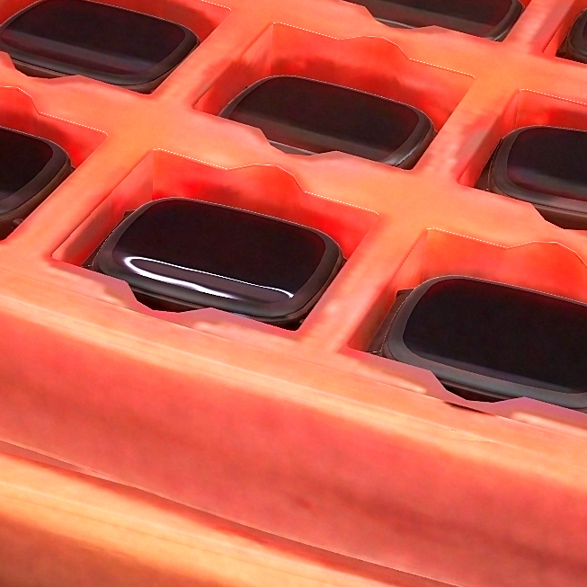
pixel (406, 124) distance to camera	50.7 cm.
depth order pixel (284, 402) vs pixel (585, 138) - farther	Pixel (585, 138).
pixel (406, 124) to pixel (361, 189) straight line	4.3 cm.
closer to camera (pixel (31, 435) vs pixel (318, 75))	Pixel (31, 435).
pixel (361, 189) z distance from camera	47.0 cm.
depth at pixel (140, 211)	46.1 cm.
